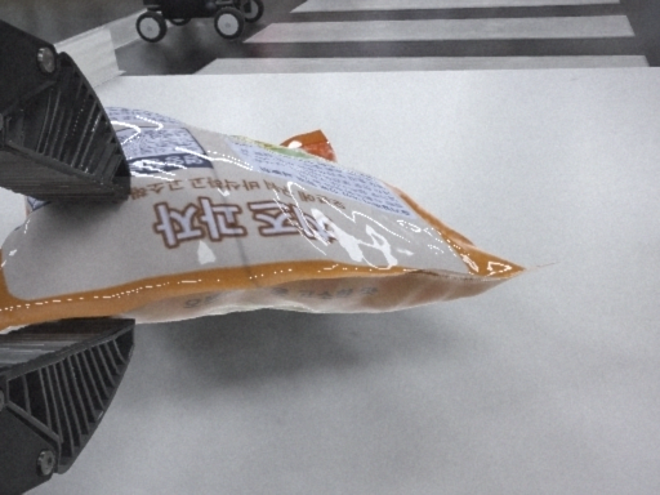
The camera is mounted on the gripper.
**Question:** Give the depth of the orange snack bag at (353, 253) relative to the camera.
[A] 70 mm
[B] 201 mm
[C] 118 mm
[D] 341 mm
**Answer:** [B]

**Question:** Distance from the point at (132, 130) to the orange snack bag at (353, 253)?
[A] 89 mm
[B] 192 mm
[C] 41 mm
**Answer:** [A]

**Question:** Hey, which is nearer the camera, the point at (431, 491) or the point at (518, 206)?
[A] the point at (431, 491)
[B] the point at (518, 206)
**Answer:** [A]

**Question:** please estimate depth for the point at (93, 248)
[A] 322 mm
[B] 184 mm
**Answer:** [B]

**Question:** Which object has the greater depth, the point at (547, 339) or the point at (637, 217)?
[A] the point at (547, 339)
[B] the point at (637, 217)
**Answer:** [B]

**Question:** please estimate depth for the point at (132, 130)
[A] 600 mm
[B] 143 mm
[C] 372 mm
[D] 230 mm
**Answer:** [D]

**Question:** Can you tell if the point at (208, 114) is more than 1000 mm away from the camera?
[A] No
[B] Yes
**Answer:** [A]

